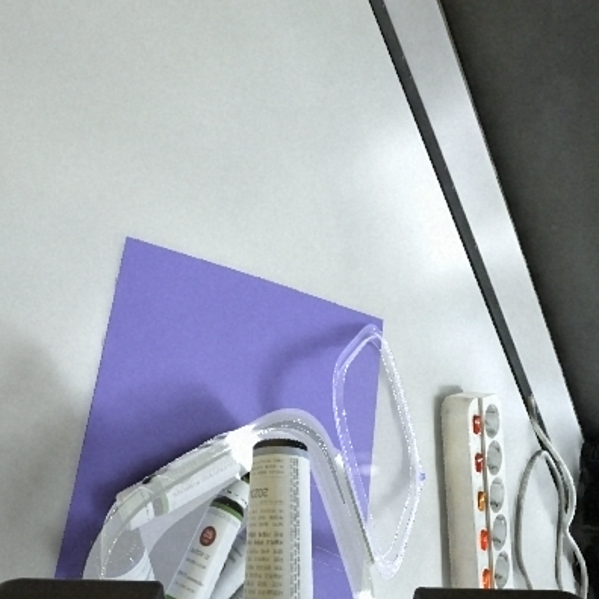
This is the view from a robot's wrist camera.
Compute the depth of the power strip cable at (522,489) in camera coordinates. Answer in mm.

~573 millimeters

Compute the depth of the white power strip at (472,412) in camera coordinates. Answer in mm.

~437 millimeters

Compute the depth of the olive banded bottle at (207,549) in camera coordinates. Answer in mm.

~216 millimeters

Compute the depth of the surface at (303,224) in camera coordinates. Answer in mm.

~340 millimeters

